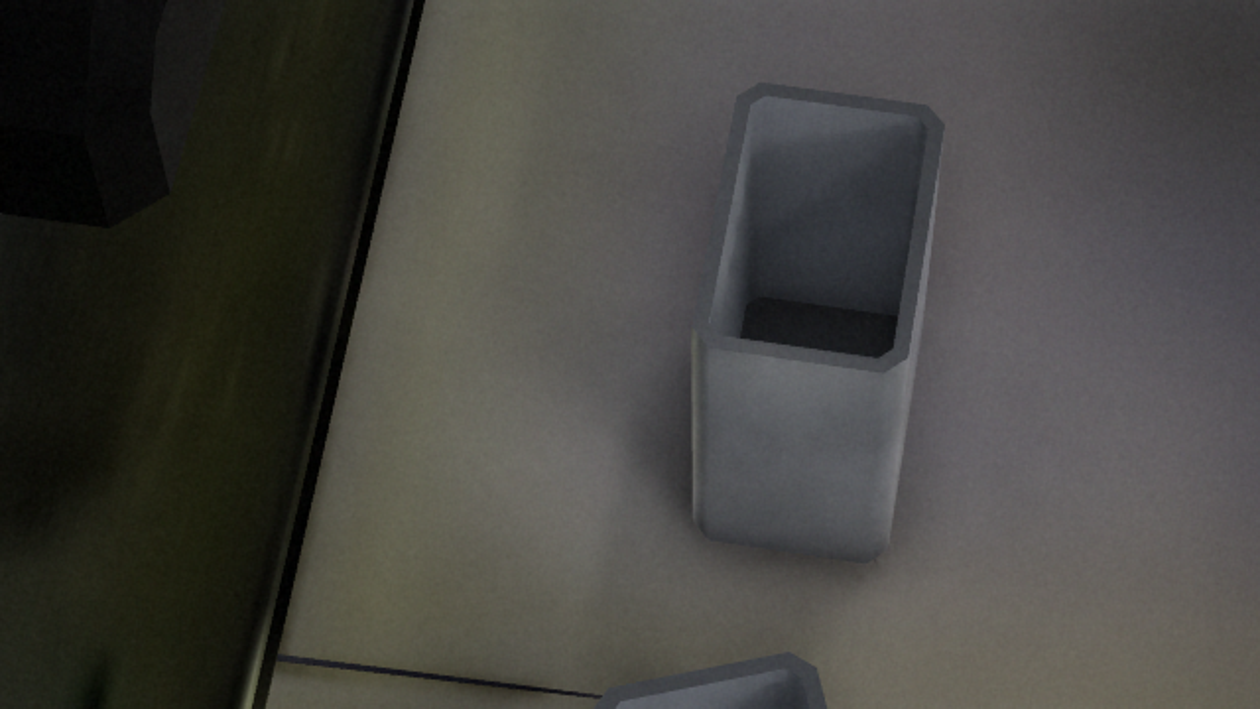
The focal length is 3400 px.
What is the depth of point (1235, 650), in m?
0.412
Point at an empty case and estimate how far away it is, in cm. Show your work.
Position in the image: (829, 217)
Edges: (773, 549), (842, 92)
Size in pixels = √((842 - 773)² + (549 - 92)²) = 462 px
Physical size ≈ 5.8 cm
Distance = focal length · physical size / size in pixels = 3400 · 5.8 / 462 = 42.7 cm
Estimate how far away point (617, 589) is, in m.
0.418
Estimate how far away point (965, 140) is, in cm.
45.0
